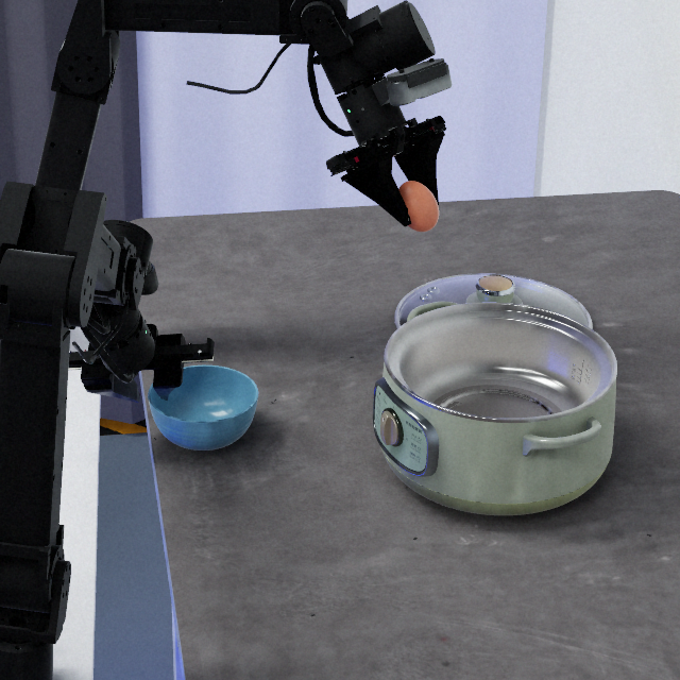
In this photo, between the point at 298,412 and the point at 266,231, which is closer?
the point at 298,412

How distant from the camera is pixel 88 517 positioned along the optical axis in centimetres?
202.3

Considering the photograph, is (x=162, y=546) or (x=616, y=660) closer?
(x=616, y=660)

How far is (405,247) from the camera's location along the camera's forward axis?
100.49 inches

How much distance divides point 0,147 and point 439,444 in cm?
147.9

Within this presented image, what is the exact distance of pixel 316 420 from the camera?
218.8cm

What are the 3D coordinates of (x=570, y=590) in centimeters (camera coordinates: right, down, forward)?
(22.3, 24.2, 192.9)

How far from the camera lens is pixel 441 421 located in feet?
6.469

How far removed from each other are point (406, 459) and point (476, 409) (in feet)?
0.434

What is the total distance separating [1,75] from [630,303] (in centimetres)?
123.1

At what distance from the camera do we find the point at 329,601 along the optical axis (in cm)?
190.6

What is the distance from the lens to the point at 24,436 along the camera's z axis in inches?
66.40

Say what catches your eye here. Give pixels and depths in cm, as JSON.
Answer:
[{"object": "blue bowl", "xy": [189, 409], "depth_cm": 218.1}, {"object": "green electric pot", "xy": [488, 395], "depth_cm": 214.1}, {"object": "egg", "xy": [423, 209], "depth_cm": 211.0}]

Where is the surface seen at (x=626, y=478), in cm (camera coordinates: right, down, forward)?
(30.2, 14.6, 209.9)

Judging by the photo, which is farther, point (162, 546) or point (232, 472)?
point (162, 546)

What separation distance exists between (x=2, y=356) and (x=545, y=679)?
57.2 cm

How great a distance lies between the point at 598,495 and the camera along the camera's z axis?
207.1 cm

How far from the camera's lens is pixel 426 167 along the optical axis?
213.7 centimetres
